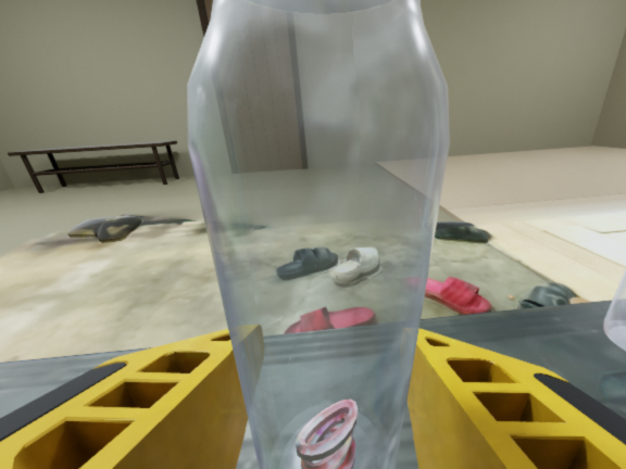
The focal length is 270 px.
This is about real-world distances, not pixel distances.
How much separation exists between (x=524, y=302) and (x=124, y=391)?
39.80 inches

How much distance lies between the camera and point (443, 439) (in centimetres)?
5.0

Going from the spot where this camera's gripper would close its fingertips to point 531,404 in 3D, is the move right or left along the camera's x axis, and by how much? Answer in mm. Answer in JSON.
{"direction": "right", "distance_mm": 34}

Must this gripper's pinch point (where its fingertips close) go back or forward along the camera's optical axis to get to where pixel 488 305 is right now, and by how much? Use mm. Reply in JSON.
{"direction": "forward", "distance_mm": 675}

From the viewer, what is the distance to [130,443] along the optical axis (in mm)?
40

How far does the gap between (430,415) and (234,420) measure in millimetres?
49

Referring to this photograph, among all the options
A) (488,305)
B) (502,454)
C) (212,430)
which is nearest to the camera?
(502,454)

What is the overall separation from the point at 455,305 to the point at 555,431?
2.871ft

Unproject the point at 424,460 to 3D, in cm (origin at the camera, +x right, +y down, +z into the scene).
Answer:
(2.8, 5.6, 6.2)

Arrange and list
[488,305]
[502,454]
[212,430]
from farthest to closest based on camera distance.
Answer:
[488,305]
[212,430]
[502,454]

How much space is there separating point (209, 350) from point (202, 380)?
0.01m

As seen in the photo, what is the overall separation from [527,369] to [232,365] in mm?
68

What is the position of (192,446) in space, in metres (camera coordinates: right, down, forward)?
(-0.022, 0.041, 0.053)

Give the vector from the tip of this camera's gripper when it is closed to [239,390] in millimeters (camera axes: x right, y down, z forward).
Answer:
(-25, 7, -13)

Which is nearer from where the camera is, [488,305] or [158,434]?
[158,434]

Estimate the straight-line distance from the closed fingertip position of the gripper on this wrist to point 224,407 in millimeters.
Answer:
35

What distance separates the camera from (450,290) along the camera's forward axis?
2.620 feet

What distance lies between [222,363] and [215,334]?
0.055 ft

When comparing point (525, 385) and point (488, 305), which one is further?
point (488, 305)

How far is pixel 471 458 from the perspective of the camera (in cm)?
4.0

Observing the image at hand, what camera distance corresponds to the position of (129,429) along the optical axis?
0.140 feet

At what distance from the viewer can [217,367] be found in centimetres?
6.1

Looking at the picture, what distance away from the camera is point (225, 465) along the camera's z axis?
66mm

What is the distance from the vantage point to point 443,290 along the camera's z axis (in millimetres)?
813

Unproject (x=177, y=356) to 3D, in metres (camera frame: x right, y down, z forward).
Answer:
(-0.032, 0.031, 0.069)

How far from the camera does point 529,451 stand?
37mm

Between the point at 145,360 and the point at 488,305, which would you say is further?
the point at 488,305
